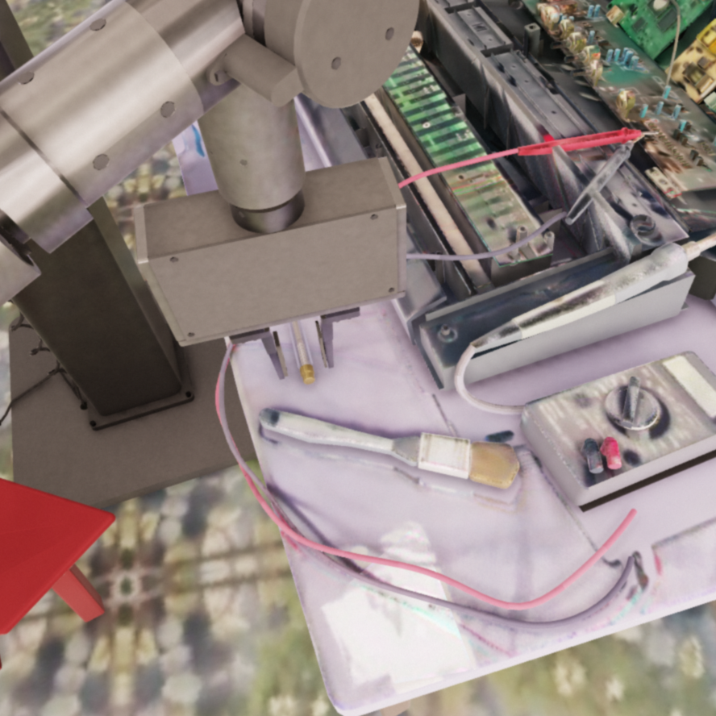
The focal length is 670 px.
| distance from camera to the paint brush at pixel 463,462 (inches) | 18.3 |
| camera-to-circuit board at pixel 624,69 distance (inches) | 26.5 |
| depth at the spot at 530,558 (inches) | 17.2 |
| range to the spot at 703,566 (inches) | 16.8 |
